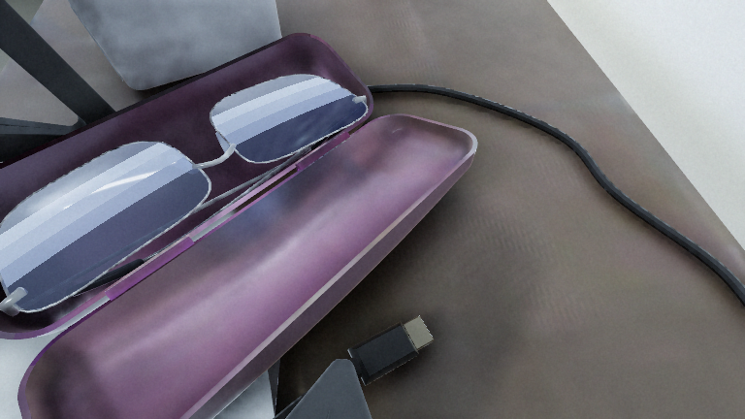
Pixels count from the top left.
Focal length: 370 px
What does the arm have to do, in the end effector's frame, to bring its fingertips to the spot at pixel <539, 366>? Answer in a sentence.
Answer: Shift 0.061 meters right, 0.013 meters down and 0.021 meters forward.
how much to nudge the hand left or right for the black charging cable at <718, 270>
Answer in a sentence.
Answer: It's 0.131 meters right.
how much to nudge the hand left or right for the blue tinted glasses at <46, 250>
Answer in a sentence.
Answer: It's 0.086 meters left.
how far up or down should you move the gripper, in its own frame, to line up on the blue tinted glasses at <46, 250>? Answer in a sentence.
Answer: Shift 0.027 meters up.
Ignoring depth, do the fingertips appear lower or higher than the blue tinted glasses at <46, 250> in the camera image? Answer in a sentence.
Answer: The fingertips are lower in the camera image.
